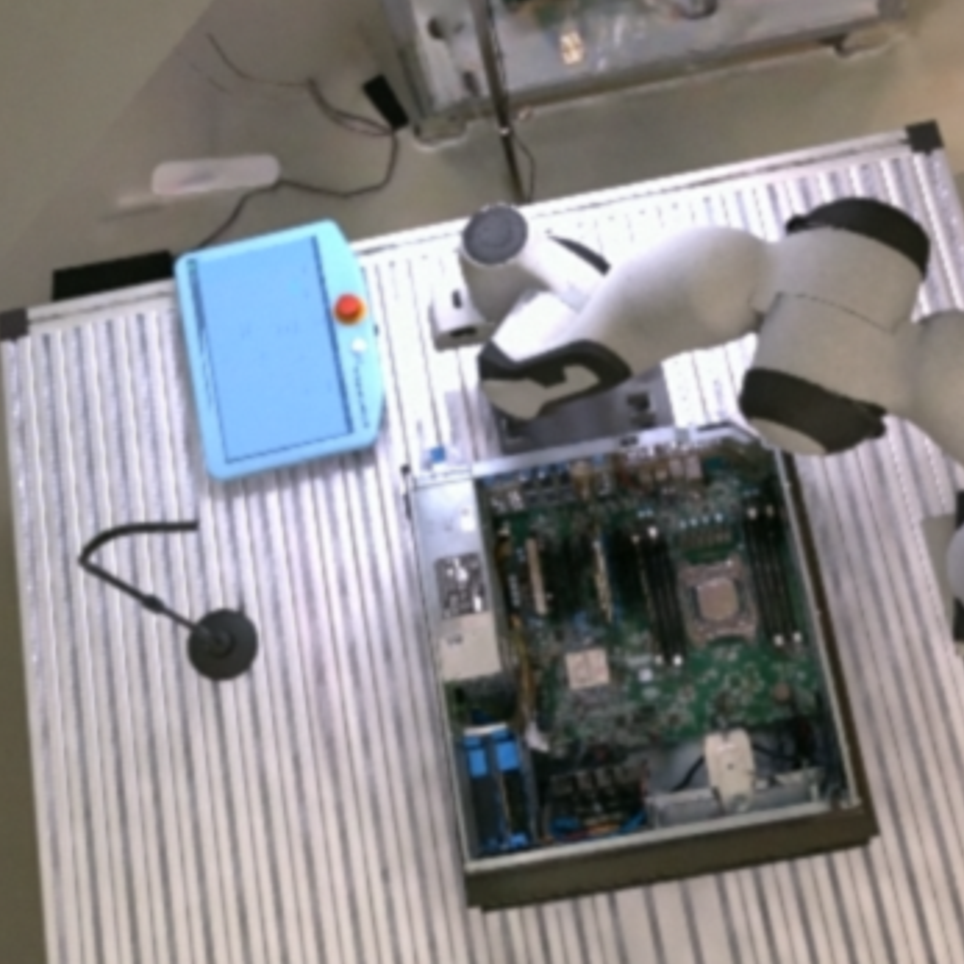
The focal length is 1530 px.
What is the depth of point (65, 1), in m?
2.872
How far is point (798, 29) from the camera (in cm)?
262.9
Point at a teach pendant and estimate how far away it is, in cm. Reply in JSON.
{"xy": [270, 404], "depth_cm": 182.4}
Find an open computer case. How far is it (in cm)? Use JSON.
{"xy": [623, 695], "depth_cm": 170.3}
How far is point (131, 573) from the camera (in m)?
1.822
